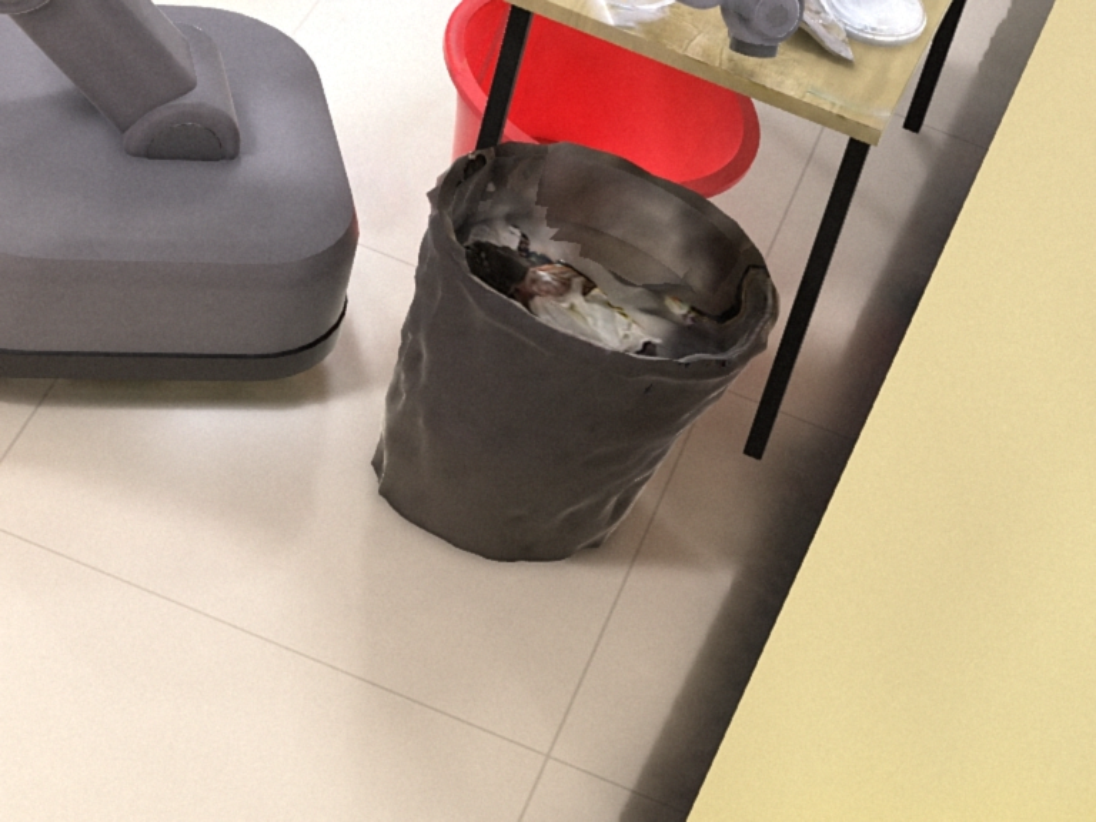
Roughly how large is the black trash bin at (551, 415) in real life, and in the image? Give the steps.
Real size ≈ 53.7 cm
Edges: (540, 561), (622, 157)
Size in pixels = √((622 − 540)² + (561 − 157)²) = 412 px
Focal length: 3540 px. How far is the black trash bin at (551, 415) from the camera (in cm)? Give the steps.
Distance from the camera = focal length × real size ÷ size in pixels = 3540 × 53.7 ÷ 412 = 461.4 cm
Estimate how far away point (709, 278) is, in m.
4.573
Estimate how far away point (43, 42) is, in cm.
450.0
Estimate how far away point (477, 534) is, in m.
4.587
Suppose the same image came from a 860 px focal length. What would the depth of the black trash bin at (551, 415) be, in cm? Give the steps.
Distance from the camera = focal length × real size ÷ size in pixels = 860 × 53.7 ÷ 412 = 112.1 cm
